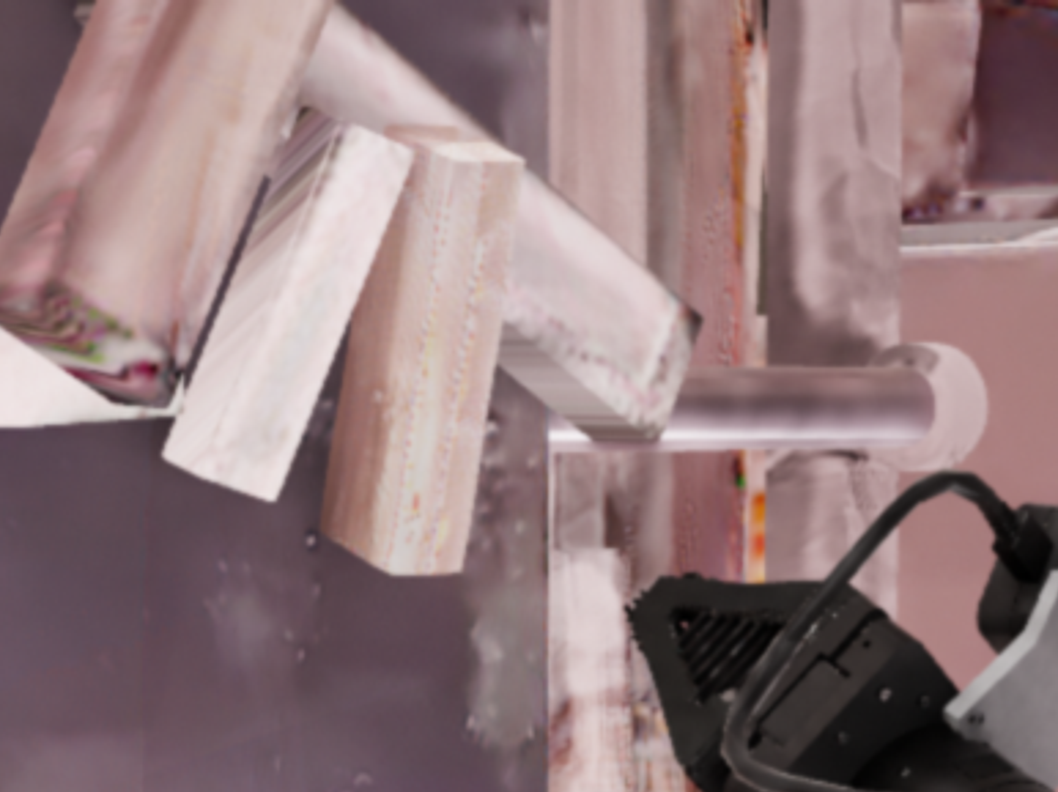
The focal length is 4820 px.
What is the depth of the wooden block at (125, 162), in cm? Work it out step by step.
Real size ~ 6.7 cm
Endpoints: (41, 128), (248, 213)
Apparent size = sqrt((248 - 41)**2 + (213 - 128)**2) = 224 px
Distance from the camera = focal length * real size / apparent size = 4820 * 6.7 / 224 = 144.2 cm
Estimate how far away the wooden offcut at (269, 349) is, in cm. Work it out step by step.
Real size ~ 11.3 cm
Endpoints: (217, 482), (359, 126)
Apparent size = sqrt((359 - 217)**2 + (482 - 126)**2) = 383 px
Distance from the camera = focal length * real size / apparent size = 4820 * 11.3 / 383 = 142.2 cm
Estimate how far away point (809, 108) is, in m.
1.83
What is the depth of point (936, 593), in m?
2.56
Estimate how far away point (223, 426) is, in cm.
143.3
